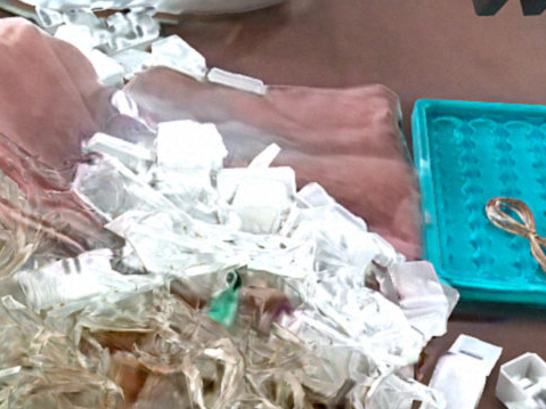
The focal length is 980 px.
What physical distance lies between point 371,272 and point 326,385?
2.33 inches

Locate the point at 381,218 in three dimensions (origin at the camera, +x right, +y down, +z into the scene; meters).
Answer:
(0.041, 0.005, 0.367)

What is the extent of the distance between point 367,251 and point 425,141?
11.0 cm

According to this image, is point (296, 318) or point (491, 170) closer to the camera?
point (296, 318)

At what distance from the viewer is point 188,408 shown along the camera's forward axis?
0.873 feet

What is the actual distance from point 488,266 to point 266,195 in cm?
9.2

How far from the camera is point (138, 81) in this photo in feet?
1.451

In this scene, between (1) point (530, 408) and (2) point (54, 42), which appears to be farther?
(2) point (54, 42)

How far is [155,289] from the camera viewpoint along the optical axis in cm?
28.8

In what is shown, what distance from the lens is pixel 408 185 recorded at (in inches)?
15.23

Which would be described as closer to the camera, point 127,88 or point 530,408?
point 530,408

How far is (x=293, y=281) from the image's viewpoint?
0.307 m

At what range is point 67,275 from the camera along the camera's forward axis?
278mm

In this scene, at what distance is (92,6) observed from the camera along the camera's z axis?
0.515 m

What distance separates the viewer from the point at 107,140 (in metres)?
0.332

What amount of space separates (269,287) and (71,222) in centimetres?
6.5

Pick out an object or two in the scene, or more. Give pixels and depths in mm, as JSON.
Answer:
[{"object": "teal tray", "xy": [466, 250], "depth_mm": 366}]

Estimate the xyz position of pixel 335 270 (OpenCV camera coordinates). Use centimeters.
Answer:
(2.0, 2.1, 31.3)
